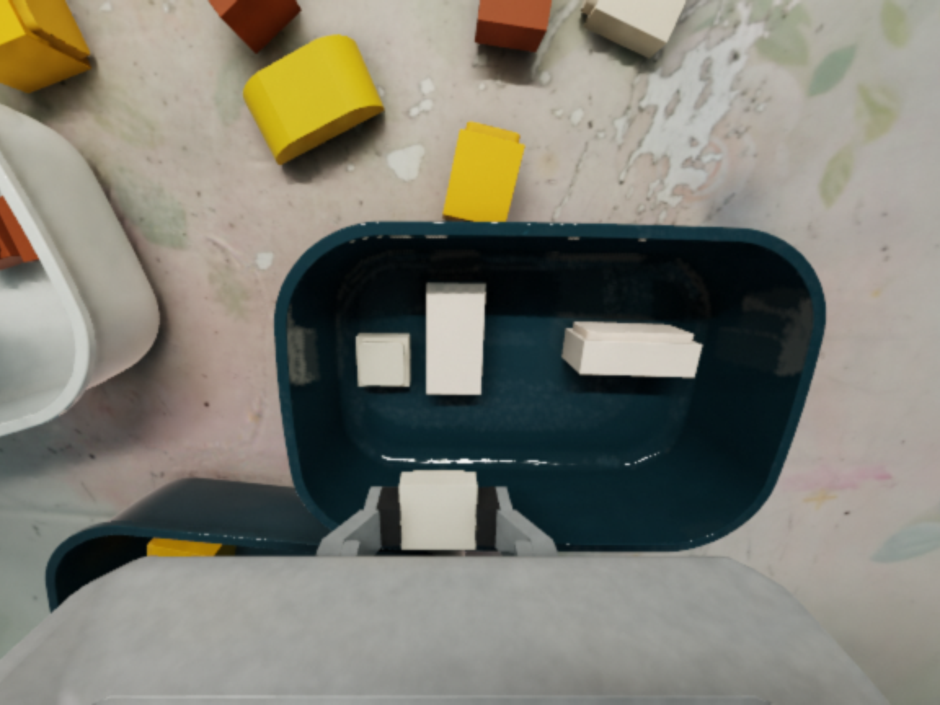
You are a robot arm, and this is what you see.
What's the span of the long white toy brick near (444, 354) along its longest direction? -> approximately 0.065 m
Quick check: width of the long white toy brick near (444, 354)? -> approximately 0.031 m
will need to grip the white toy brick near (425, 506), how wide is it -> approximately 0.030 m
